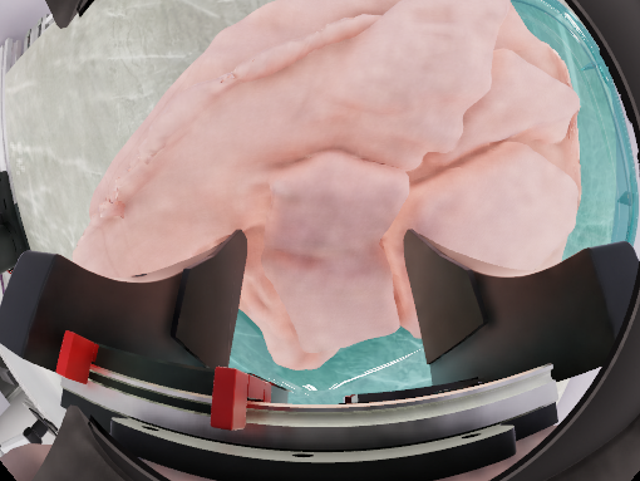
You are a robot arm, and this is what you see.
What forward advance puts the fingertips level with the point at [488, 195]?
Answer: 0.9 cm
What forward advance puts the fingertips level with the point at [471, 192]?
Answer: 1.3 cm
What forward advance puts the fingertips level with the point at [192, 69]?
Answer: 3.9 cm
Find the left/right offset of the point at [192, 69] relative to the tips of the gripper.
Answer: 6.2 cm left
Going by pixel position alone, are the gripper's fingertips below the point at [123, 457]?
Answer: no
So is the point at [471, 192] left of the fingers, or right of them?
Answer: right
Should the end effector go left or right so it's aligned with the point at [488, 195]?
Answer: right
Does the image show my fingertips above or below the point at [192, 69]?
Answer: below
